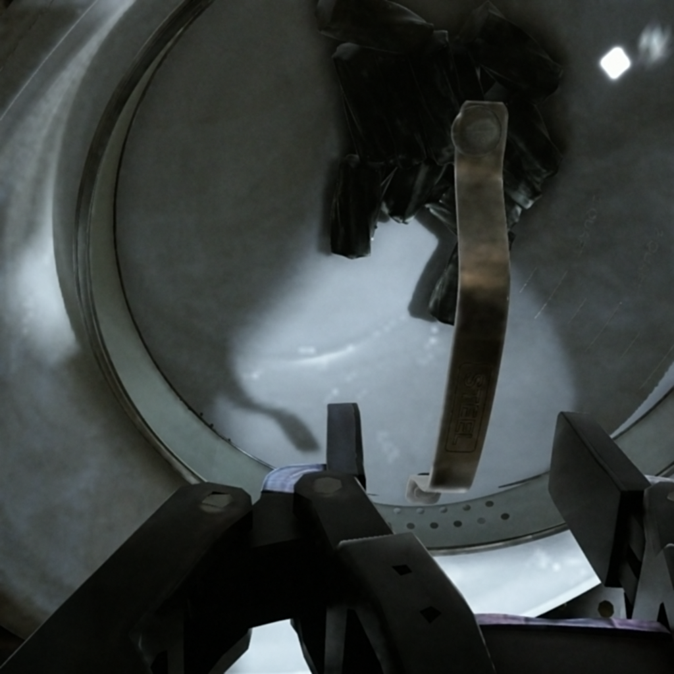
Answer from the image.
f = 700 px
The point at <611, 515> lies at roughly five inches from the camera.
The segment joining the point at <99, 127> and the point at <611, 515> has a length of six inches.
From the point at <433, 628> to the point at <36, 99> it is four inches.
